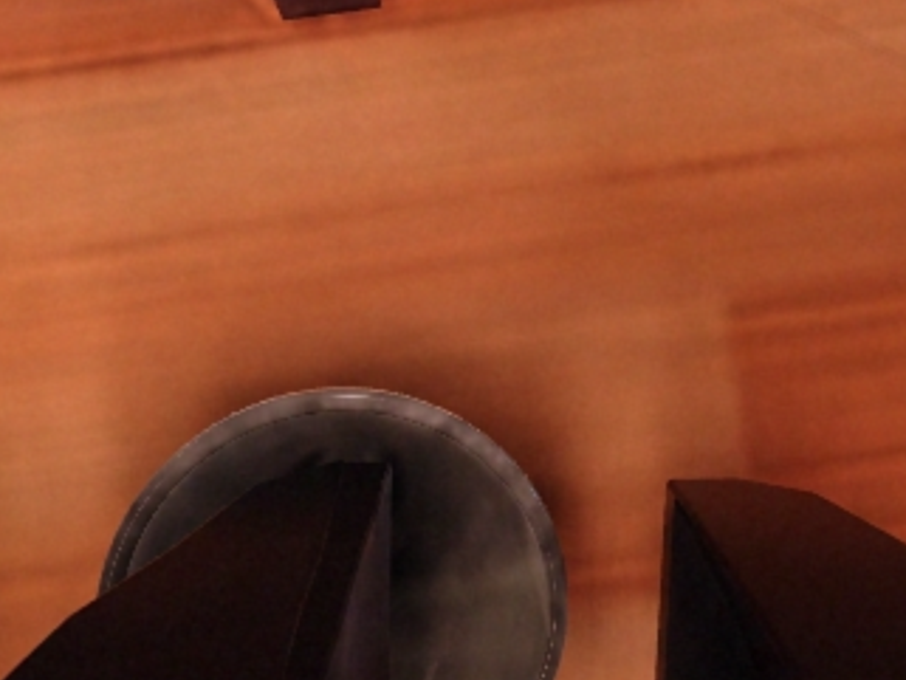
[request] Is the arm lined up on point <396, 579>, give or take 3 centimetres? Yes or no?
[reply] Yes
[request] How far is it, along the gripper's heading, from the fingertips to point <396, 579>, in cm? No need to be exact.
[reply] 1 centimetre
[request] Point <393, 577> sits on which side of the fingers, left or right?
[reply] Left
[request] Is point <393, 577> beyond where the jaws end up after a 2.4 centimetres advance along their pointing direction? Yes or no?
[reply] No
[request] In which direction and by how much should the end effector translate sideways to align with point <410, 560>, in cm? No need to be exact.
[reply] 1 centimetre to the left
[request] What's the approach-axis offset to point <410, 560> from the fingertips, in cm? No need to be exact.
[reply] 1 centimetre
